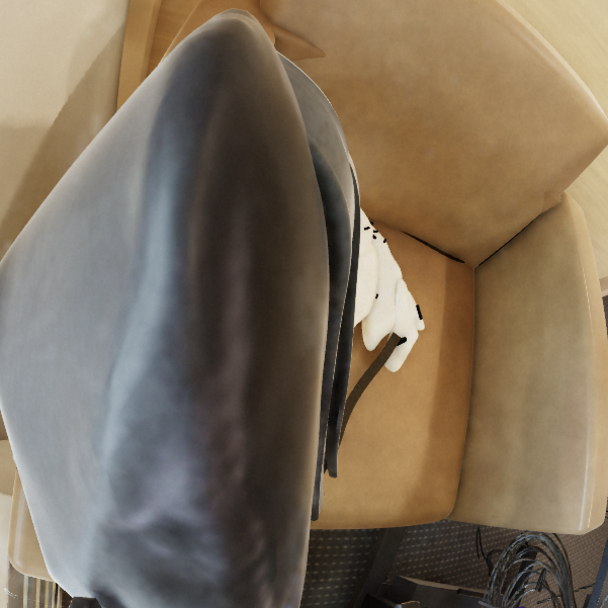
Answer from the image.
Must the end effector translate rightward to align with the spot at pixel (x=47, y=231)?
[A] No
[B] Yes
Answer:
A
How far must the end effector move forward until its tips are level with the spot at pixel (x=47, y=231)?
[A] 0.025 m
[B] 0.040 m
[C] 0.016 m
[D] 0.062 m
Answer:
D
